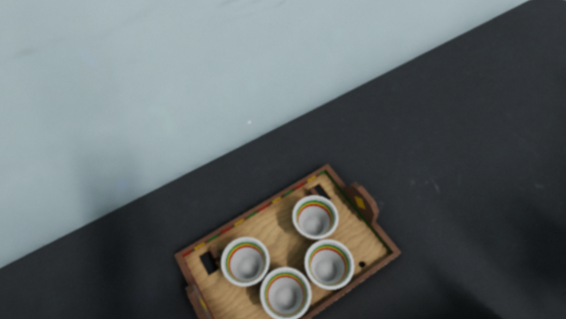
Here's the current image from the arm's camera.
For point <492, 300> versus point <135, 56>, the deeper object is point <492, 300>.
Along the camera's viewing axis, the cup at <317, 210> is 306 mm out.
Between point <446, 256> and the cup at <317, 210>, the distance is 125 mm.
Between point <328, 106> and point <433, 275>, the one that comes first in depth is point <433, 275>.
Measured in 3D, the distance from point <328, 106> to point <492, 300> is 247 mm.
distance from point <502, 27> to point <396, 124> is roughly 231 mm
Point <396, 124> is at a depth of 381 mm.
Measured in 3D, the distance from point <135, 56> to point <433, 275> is 305 mm.
